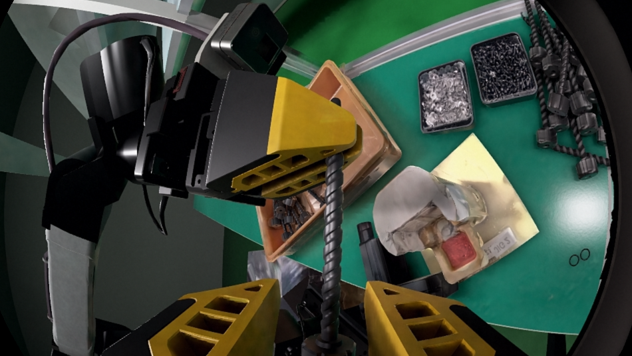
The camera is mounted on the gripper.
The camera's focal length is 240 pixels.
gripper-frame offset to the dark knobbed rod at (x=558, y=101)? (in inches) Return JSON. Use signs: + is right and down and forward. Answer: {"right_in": 9.0, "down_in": -3.5, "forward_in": 3.9}
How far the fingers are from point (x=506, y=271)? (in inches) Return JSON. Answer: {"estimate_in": 10.1}
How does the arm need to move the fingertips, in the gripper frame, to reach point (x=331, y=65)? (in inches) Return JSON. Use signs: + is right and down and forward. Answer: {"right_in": 0.4, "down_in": -4.9, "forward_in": 16.0}
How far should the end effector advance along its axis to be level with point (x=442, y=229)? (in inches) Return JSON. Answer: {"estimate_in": 4.6}
